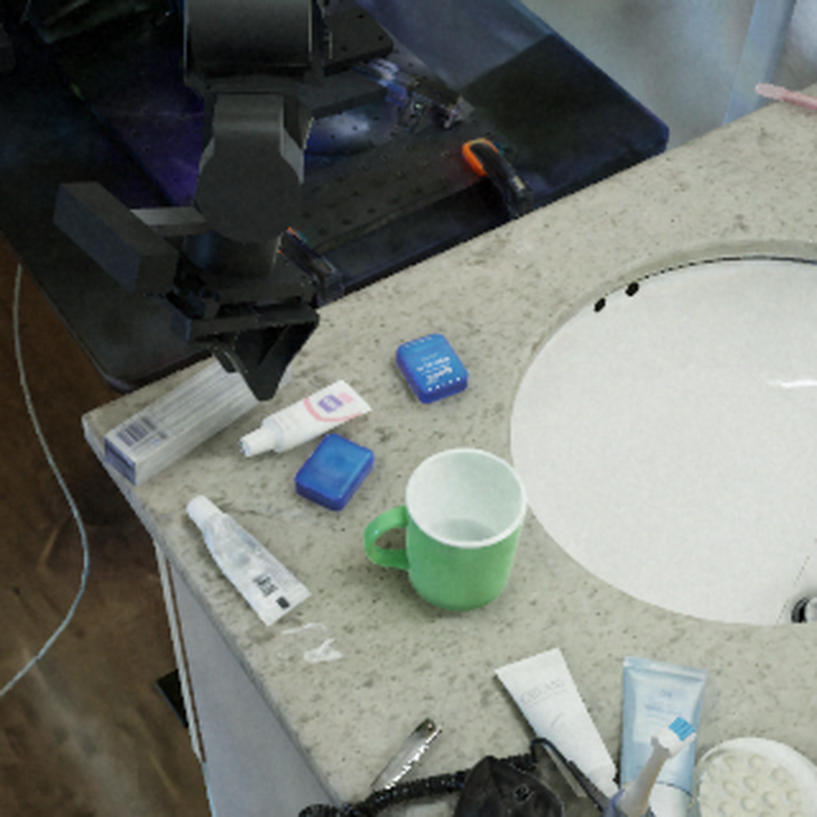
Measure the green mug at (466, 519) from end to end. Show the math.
Physical span ≈ 10.5 cm
Edge pixels: (412, 584), (512, 467)
Apparent span = √((512 − 412)² + (584 − 467)²) = 154 px
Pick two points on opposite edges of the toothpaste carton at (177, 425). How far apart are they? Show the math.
Physical span ≈ 4.2 cm
Edge pixels: (159, 398), (193, 447)
Apparent span = √((193 − 159)² + (447 − 398)²) = 60 px
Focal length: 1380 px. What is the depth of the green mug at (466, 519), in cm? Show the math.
Depth = focal length × physical span / apparent span = 1380 × 10.5 / 154 = 94.1 cm
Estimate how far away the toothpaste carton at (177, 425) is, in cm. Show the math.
Depth = focal length × physical span / apparent span = 1380 × 4.2 / 60 = 96.6 cm
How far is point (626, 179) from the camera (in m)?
1.20
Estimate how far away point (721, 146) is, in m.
1.24
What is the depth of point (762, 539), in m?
1.14
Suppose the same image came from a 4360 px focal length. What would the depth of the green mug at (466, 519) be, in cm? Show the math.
Depth = focal length × physical span / apparent span = 4360 × 10.5 / 154 = 297.3 cm
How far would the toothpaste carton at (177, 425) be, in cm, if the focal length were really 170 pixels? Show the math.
Depth = focal length × physical span / apparent span = 170 × 4.2 / 60 = 11.9 cm
